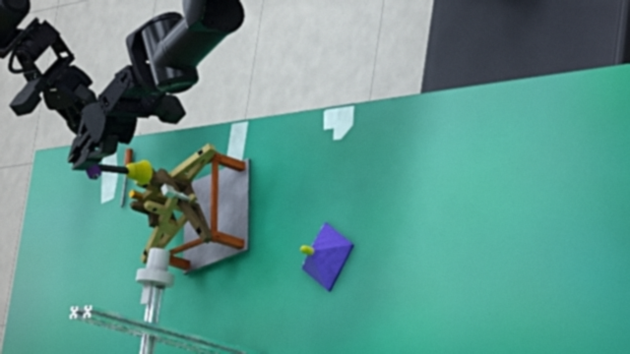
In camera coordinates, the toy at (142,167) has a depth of 463 cm.
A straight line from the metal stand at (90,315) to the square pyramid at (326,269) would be 44 cm long.
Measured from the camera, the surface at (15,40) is 486 cm away.
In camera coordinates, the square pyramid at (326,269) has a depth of 448 cm.
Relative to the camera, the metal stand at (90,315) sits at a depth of 433 cm.
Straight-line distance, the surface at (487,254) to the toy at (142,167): 75 cm.
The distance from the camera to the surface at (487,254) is 422 cm.
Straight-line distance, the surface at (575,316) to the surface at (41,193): 159 cm.
